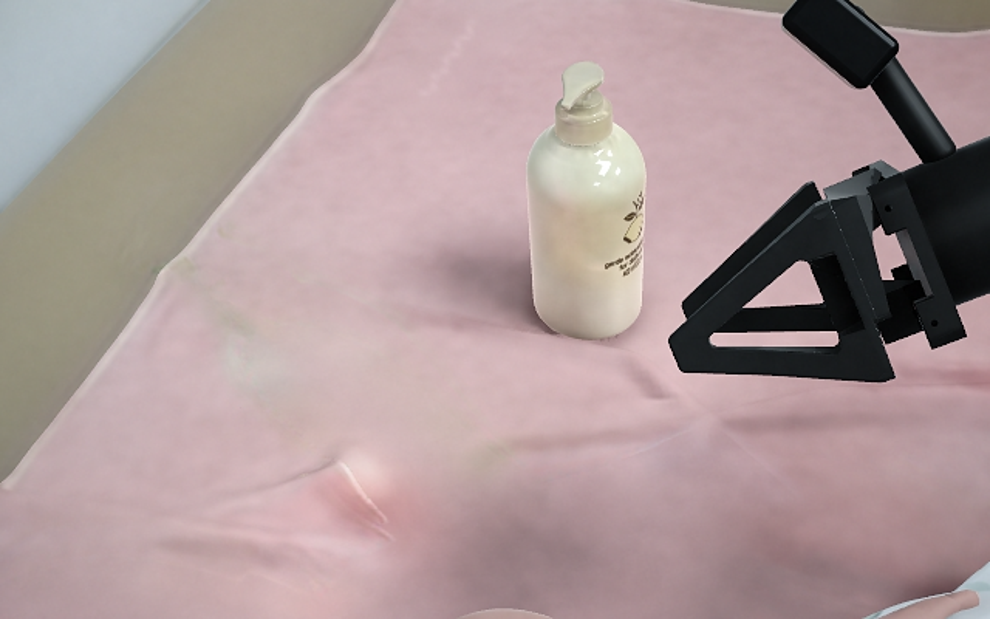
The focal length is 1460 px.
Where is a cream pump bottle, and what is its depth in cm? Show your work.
Location: (591, 257)
Endpoints: (529, 231), (643, 231)
Apparent size = 643 − 529 = 114 px
Actual size ≈ 6.8 cm
Distance from the camera = focal length × actual size ÷ apparent size = 1460 × 6.8 ÷ 114 = 87.1 cm
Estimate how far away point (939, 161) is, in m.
0.561
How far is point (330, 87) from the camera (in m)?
1.137
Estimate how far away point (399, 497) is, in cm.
81.2
